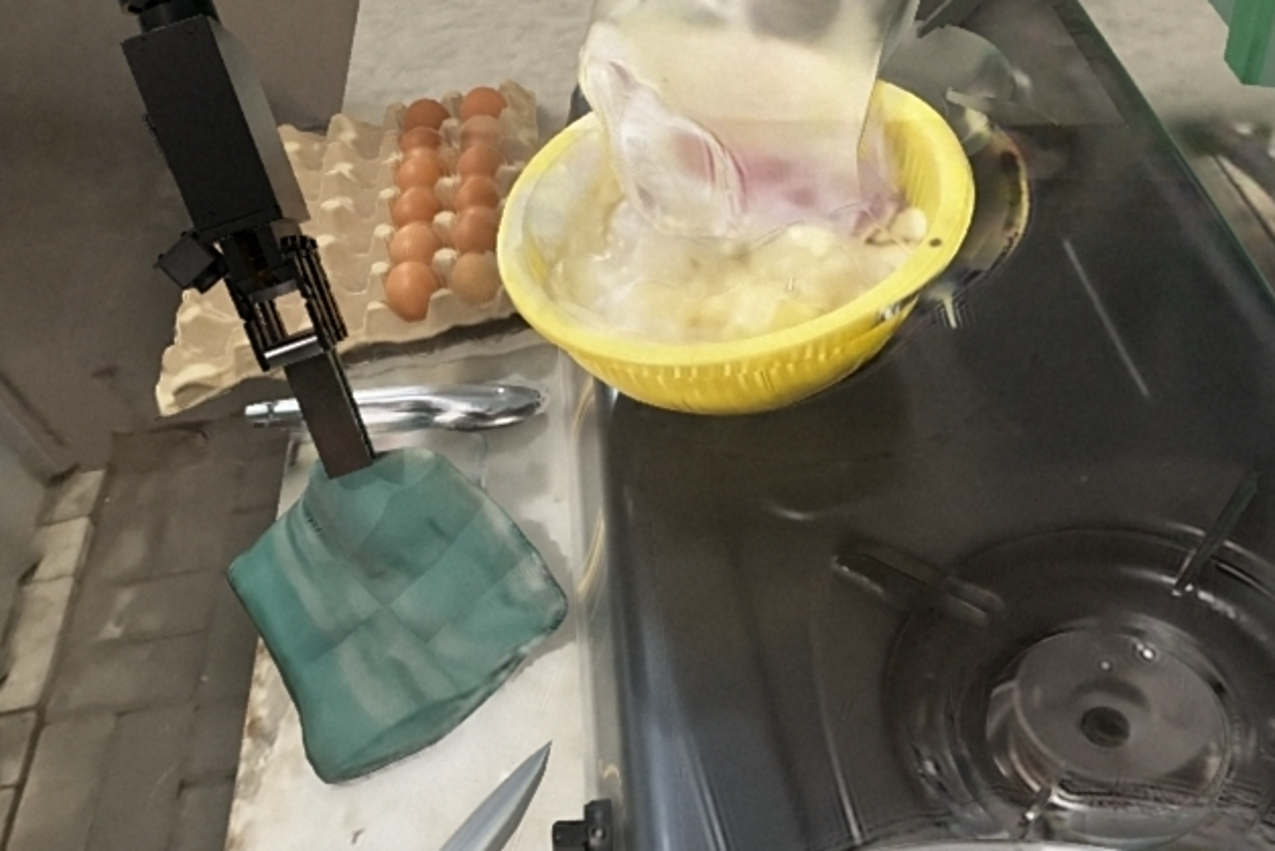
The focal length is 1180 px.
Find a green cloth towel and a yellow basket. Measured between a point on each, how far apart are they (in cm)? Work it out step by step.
Green cloth towel: pixel (435, 606), depth ≈ 64.8 cm
Yellow basket: pixel (532, 206), depth ≈ 58.6 cm
Gap across the image ≈ 21.2 cm
Depth gap = 64.8 − 58.6 = 6.2 cm
Distance = √(gap across the image² + depth gap²) = √(21.2² + 6.2²) = 22.1 cm
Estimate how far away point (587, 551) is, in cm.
62.8
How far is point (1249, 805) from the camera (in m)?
0.44
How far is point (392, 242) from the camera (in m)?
0.86
